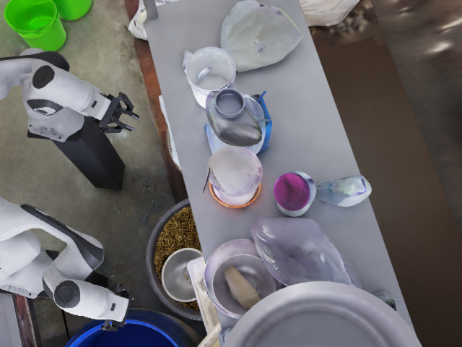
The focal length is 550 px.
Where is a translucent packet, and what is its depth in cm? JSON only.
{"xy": [355, 187], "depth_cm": 155.2}
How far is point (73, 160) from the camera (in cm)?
250.1
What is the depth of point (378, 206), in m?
2.78
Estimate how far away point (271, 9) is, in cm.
174.6
